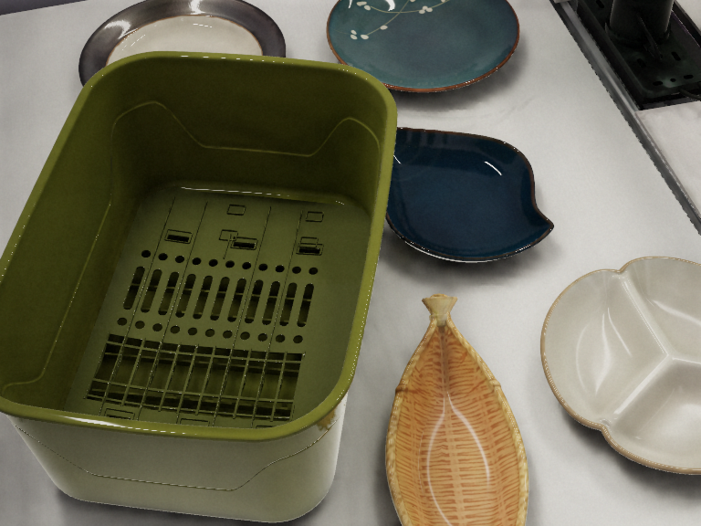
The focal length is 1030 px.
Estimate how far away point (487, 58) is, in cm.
114.4
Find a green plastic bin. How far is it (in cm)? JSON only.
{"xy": [204, 190], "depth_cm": 102.3}
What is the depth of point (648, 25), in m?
1.11
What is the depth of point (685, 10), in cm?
120.7
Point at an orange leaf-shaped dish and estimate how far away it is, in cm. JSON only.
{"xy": [453, 478], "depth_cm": 82.9}
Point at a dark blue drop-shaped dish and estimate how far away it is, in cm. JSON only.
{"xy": [469, 202], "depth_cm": 102.0}
